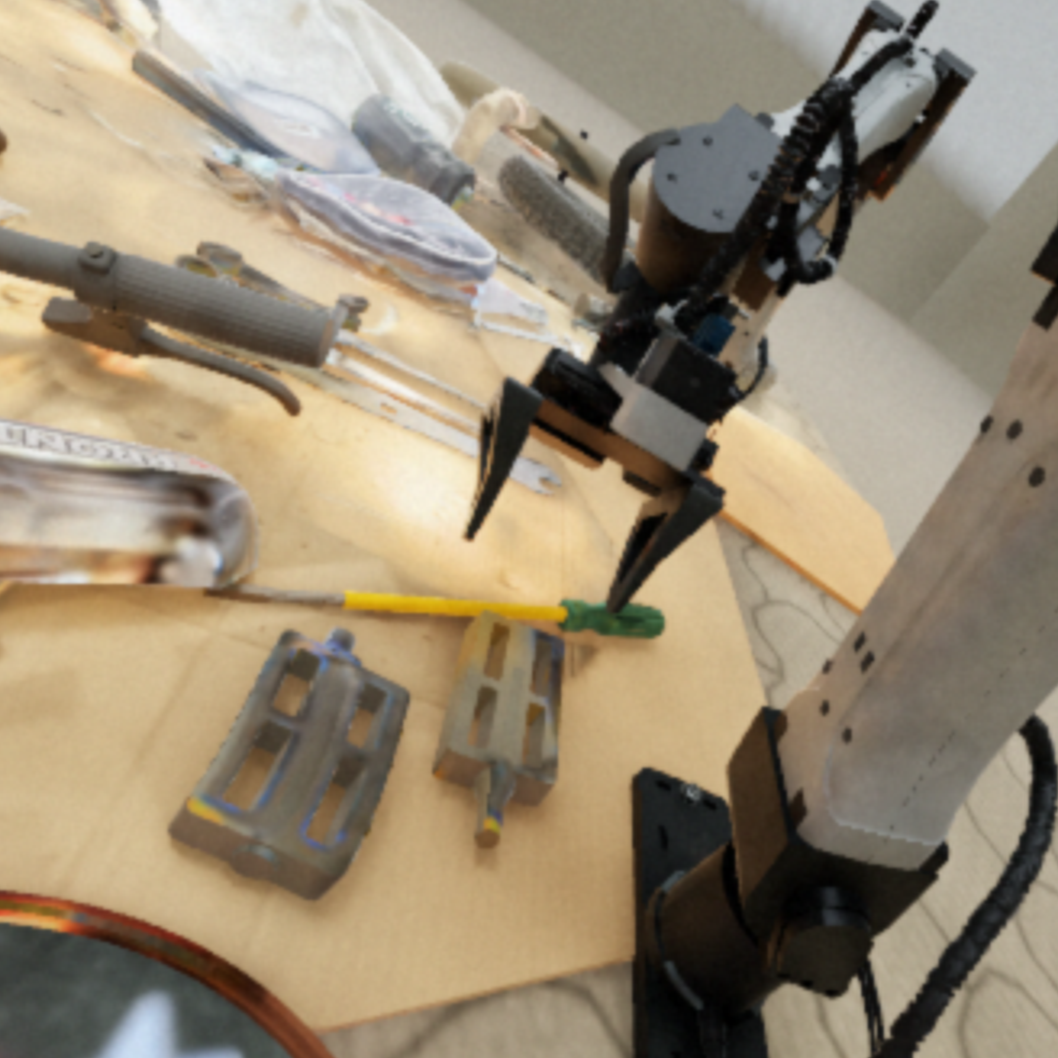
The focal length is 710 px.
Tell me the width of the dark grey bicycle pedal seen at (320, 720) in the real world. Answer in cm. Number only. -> 6.8
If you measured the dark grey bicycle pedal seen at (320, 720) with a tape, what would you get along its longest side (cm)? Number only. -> 10.2
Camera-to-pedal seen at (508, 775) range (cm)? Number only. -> 35.1
